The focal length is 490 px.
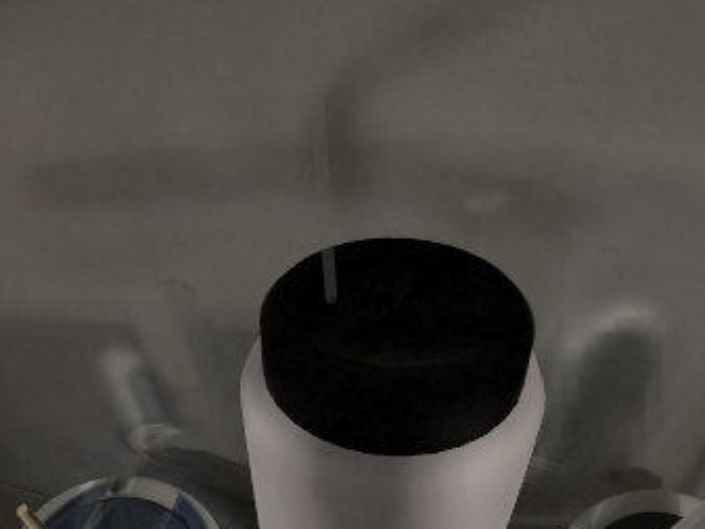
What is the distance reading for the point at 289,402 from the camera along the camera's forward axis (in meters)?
0.07

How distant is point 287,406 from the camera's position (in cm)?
6.8

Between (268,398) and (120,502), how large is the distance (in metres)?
0.23

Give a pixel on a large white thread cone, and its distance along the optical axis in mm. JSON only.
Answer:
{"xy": [402, 381], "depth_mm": 58}

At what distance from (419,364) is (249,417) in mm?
30

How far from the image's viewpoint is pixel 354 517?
0.207 ft

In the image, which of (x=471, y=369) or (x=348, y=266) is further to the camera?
(x=348, y=266)

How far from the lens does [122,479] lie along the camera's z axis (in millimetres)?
241

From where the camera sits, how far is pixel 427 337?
0.07m

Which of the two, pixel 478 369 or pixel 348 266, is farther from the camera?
pixel 348 266

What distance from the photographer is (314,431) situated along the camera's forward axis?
2.55 inches

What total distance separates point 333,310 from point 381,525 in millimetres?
34

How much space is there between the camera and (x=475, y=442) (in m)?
0.06

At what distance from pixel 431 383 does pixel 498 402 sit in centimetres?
1.2

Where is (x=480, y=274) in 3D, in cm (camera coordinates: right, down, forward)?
(2.1, 0.1, 8.0)

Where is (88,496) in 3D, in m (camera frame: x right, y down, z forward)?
(-0.157, 0.130, 0.232)

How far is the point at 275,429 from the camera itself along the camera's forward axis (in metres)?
0.07
